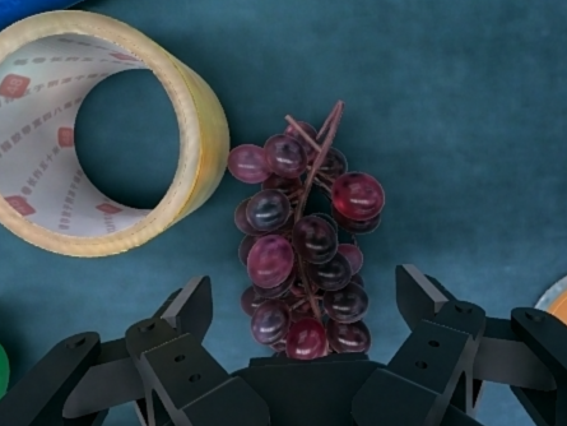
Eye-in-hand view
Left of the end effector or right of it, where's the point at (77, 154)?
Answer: I'm going with left.
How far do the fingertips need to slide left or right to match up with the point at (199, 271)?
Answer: 5.8 cm to the left, more or less.
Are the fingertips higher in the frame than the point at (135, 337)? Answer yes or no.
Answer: Yes.
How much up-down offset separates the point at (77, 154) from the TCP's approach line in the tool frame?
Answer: Moving 6.1 cm up aligns it.
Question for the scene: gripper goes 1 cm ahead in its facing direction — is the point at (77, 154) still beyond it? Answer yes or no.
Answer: Yes
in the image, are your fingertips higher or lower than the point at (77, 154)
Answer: The fingertips are lower in the image.
